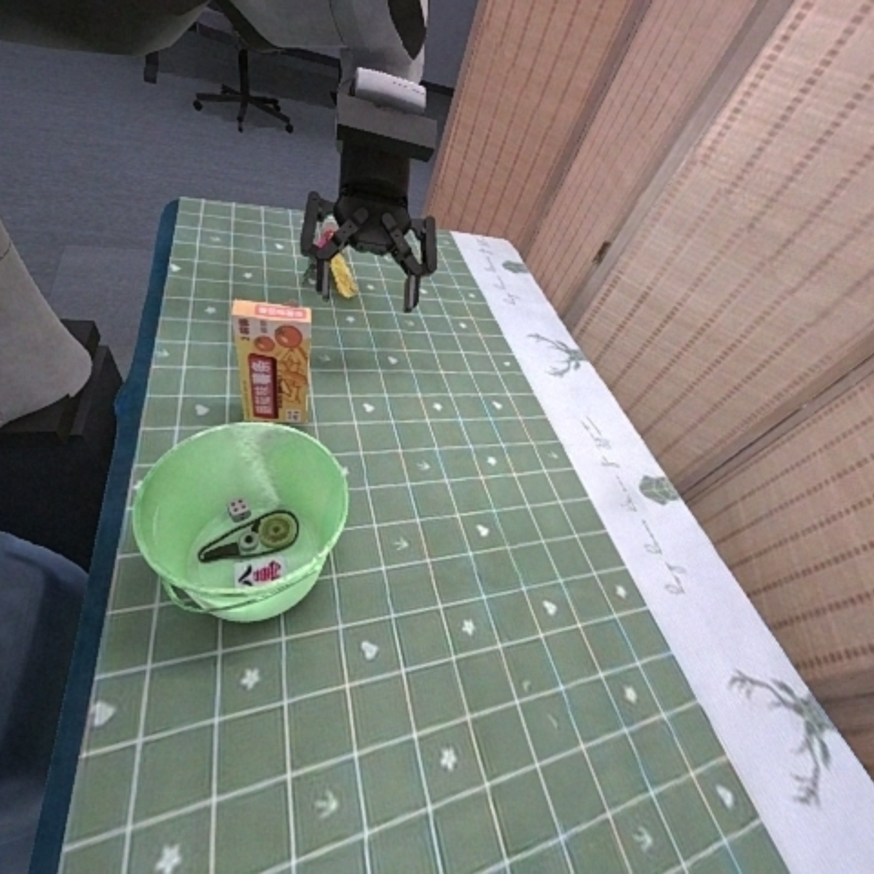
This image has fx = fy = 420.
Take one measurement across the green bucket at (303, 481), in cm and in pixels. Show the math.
Actual span ≈ 16.2 cm
Edge pixels: (240, 422), (240, 620)
Apparent span = 620 − 422 = 198 px
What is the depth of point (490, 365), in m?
0.686
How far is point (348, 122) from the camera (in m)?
0.370
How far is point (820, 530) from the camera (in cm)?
65.5
